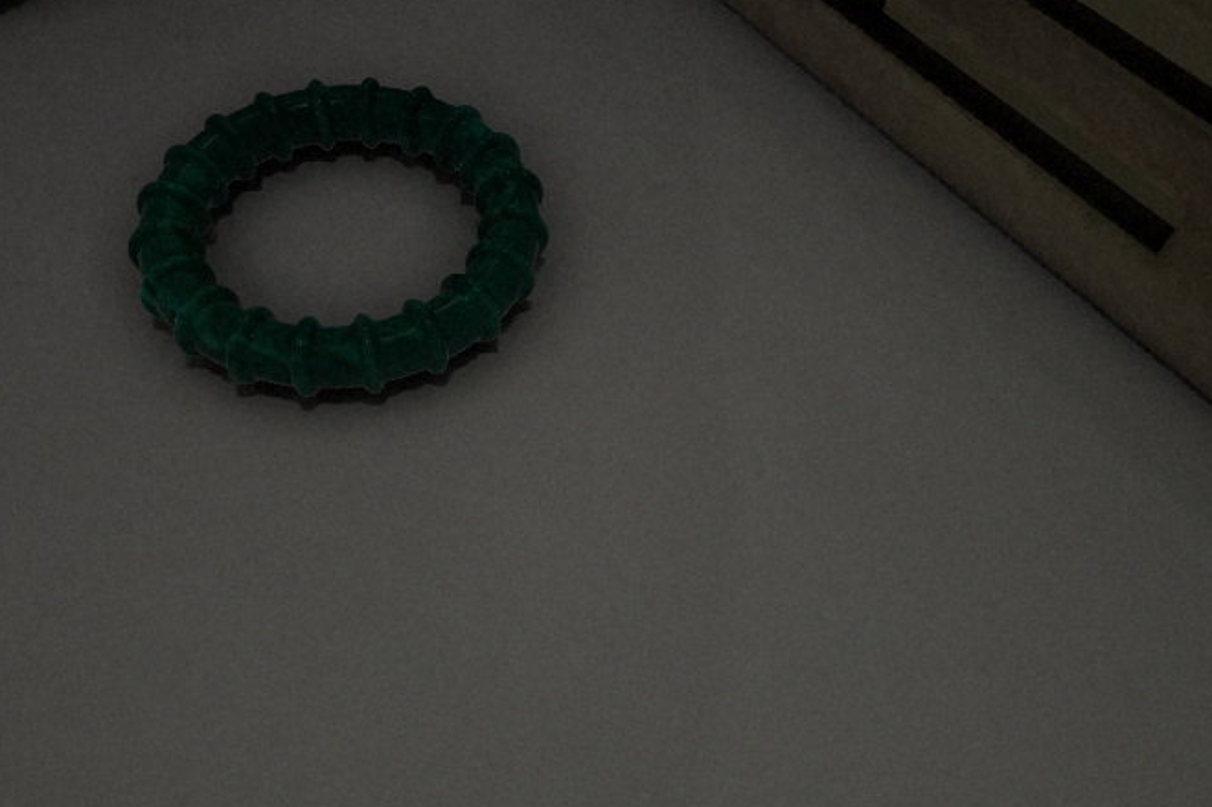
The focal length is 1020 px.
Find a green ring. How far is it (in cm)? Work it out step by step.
Location: (182, 230)
Edges: (127, 248), (545, 225)
Apparent span = √((545 − 127)² + (248 − 225)²) = 419 px
True span ≈ 6.2 cm
Distance from the camera = focal length × true span ÷ apparent span = 1020 × 6.2 ÷ 419 = 15.1 cm
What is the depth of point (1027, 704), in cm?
12.4
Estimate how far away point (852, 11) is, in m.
0.182
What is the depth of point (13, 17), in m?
0.197
